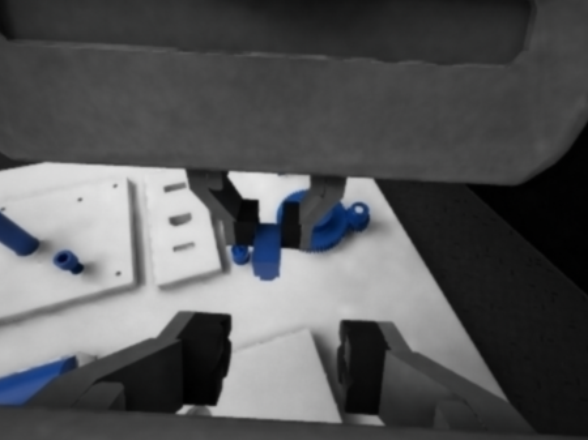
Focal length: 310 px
What's the depth of the blue peg at <20, 236> in this frame? Reply in plain English. -> That's 22.6 cm.
Give me the direct distance from the spot at pixel <63, 77> to the blue peg at <20, 236>. Reply in plain English. -> 19.8 cm
Estimate the camera's range to the spot at pixel <275, 98>. Reply in plain English. -> Looks like 9.3 cm.
What's the distance from my viewpoint to the spot at pixel <420, 80>? Reply in plain English. -> Estimated at 8.9 cm.
Of the two, the spot at pixel <63, 77> and the spot at pixel <401, 257>, which one is farther back? Reply in plain English. -> It would be the spot at pixel <401, 257>.
What's the depth of the spot at pixel <341, 244> in this frame? Reply in plain English. -> That's 26.3 cm.
